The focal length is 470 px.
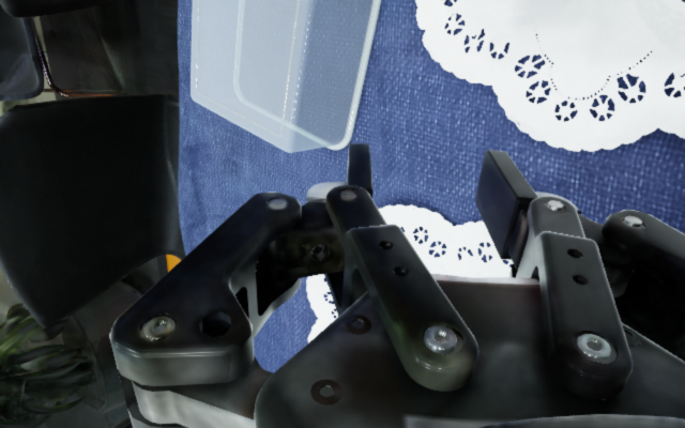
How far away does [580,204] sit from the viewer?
270mm

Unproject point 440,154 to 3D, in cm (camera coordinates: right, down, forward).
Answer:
(6.6, -4.0, 31.6)

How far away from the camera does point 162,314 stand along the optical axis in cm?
8.5

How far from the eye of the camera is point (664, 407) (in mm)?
76

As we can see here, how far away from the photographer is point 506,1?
0.257 meters

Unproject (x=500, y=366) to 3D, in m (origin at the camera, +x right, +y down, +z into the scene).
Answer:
(0.027, 0.026, 0.082)

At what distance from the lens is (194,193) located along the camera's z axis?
502 mm

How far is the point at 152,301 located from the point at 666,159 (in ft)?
0.817

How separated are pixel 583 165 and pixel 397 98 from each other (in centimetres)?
12.5

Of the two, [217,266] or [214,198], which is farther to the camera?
[214,198]

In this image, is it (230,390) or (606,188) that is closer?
(230,390)

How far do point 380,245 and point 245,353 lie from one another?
35 millimetres

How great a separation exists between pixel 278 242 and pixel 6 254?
0.959 metres

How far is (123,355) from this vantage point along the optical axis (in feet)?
0.259

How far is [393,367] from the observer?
0.081 m

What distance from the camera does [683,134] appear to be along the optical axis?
0.221 m

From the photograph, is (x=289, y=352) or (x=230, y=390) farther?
(x=289, y=352)
